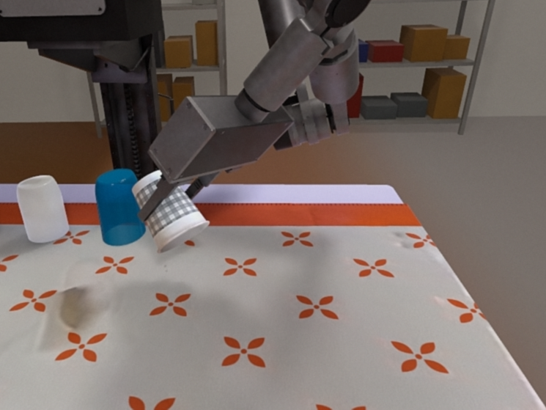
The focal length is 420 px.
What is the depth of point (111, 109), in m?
1.11
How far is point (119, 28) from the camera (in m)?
0.74
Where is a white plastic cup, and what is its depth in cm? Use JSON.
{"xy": [43, 211], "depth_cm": 64.7}
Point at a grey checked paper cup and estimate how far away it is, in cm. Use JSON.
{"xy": [168, 222], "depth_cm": 50.2}
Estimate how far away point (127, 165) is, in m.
1.21
